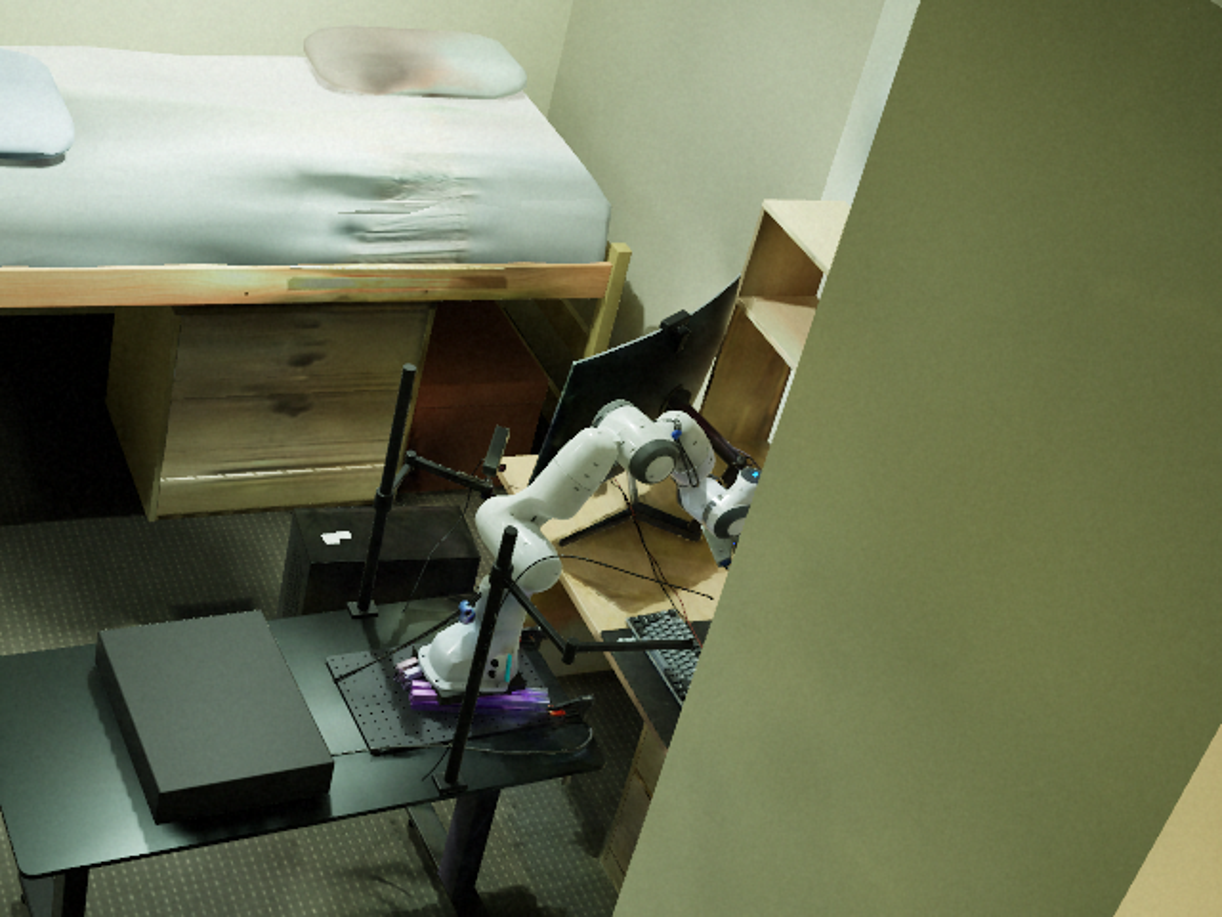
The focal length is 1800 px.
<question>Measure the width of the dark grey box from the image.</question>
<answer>0.37 m</answer>
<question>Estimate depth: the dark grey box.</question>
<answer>3.57 m</answer>
